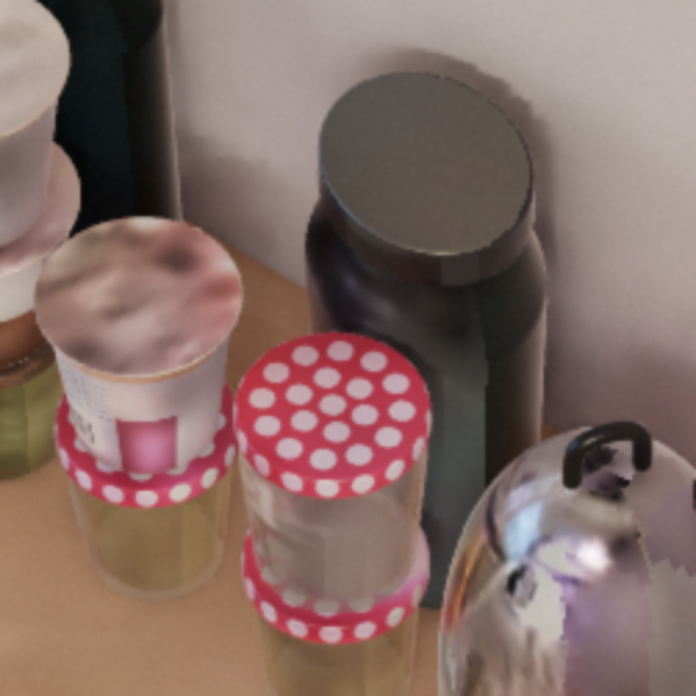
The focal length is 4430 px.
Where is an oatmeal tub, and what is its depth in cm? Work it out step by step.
Pixel: (131, 278)
Endpoints: (112, 222), (194, 457)
Size in pixels = sqrt((194 - 112)^2 + (457 - 222)^2) = 249 px
True size ≈ 10.4 cm
Depth = focal length * true size / size in pixels = 4430 * 10.4 / 249 = 185.0 cm
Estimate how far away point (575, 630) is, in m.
1.67
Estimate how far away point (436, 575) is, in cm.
188.3
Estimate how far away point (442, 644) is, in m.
1.75
